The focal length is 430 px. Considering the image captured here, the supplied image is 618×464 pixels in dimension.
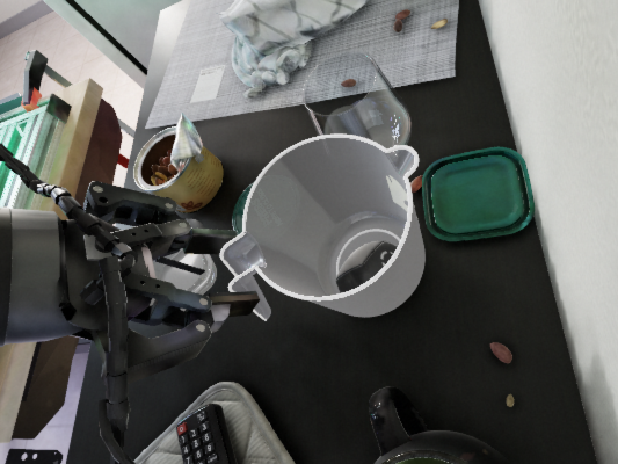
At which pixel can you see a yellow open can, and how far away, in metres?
[208, 180], 0.513 metres

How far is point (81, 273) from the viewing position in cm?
25.6

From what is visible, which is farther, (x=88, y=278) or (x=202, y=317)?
(x=202, y=317)

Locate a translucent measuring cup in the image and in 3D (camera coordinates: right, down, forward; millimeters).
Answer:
(333,180), at (22, -45, 377)

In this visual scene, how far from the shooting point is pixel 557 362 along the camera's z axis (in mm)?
309

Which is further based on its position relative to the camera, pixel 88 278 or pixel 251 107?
pixel 251 107

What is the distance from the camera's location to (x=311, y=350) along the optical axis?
1.306 ft

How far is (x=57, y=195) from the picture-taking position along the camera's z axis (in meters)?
0.27

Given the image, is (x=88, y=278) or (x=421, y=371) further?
(x=421, y=371)

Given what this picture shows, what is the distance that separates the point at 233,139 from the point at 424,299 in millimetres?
326

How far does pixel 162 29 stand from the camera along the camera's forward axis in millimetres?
746

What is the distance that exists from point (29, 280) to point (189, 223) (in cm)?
12.2

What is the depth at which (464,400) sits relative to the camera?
0.33m

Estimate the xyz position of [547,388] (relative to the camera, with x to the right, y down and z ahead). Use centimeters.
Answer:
(17.3, 11.3, 30.6)

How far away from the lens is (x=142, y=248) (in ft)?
0.94

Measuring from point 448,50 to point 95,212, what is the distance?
38.6cm

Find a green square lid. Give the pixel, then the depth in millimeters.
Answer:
(463, 205), 385 millimeters

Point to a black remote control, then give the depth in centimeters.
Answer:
(202,448), 36.6 centimeters

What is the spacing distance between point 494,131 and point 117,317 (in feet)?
1.17

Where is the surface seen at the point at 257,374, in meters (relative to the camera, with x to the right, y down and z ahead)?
(-0.048, 0.136, 0.413)

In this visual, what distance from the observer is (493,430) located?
311 millimetres
